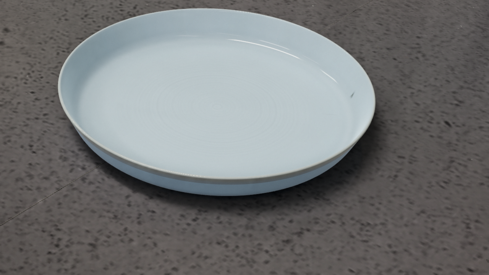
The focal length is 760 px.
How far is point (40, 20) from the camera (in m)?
0.487
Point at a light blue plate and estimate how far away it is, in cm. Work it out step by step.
Position in the image: (211, 107)
Edge pixels: (60, 102), (375, 102)
Apparent size = 375 - 60 = 315 px
True size ~ 16.7 cm
Distance from the camera = focal length * true size / apparent size = 760 * 16.7 / 315 = 40.3 cm
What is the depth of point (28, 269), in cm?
31.3
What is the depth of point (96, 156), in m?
0.377
